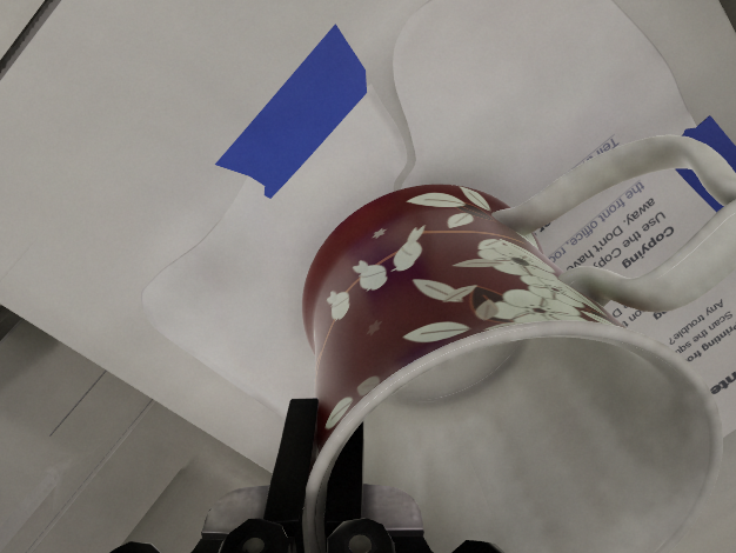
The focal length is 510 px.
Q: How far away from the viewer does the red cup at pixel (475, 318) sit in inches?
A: I'd estimate 4.0 in.
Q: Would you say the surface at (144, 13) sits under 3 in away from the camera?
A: No.
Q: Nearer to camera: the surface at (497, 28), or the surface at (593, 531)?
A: Closer: the surface at (593, 531)
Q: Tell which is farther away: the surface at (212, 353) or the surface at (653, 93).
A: That's the surface at (212, 353).
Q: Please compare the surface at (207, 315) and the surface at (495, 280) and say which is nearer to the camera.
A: It's the surface at (495, 280).
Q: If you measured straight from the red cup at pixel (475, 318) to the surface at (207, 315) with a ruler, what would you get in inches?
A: Roughly 5.7 in.
